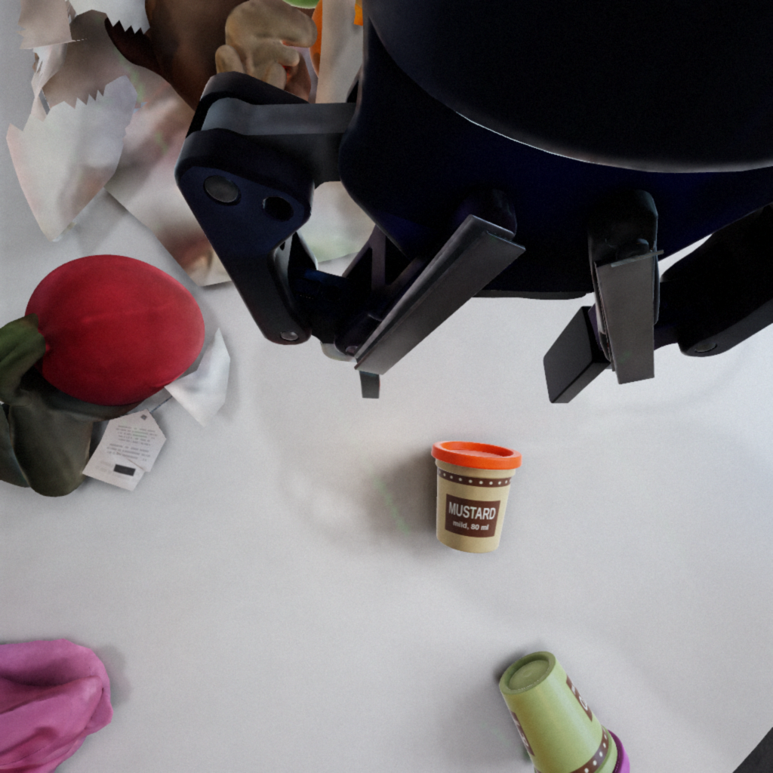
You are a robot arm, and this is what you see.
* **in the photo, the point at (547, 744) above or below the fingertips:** below
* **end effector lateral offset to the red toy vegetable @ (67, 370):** left by 7.1 in
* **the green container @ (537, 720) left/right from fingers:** right by 2.0 in
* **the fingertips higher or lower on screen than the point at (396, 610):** higher
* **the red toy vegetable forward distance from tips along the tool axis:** 0.6 in
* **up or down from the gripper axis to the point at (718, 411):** up
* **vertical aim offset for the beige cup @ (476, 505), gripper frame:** down by 1.5 in
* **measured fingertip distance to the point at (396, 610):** 6.4 in
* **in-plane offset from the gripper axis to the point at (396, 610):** left by 0.9 in and down by 3.6 in
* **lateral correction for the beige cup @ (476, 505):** right by 0.7 in
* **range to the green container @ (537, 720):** 8.5 in
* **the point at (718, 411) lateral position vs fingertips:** right by 7.7 in
